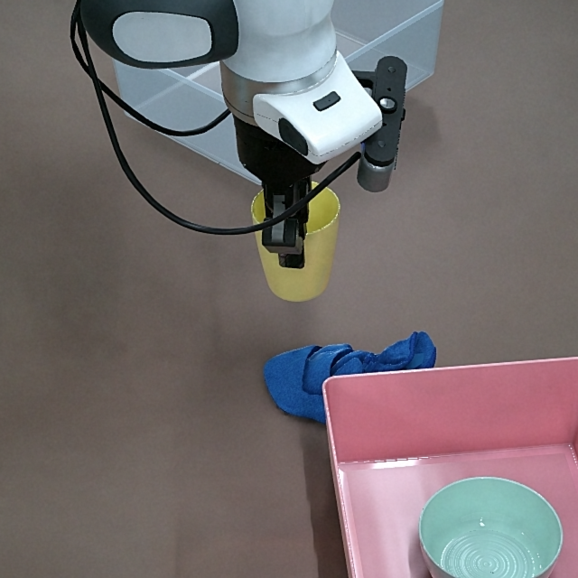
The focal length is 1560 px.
[INFO] the spot at <247, 90> distance to camera: 1.1 m.
[INFO] distance from the spot at <78, 238> to the spot at <51, 541>: 0.4 m.
[INFO] farther item, the spot at <51, 541> vs the spot at <500, 157>: The spot at <500, 157>.
[INFO] the spot at <471, 299> camera range: 1.6 m.
[INFO] depth to the spot at <55, 41>: 2.0 m.
[INFO] direct distance the spot at <508, 269>–the spot at <55, 41>: 0.7 m.
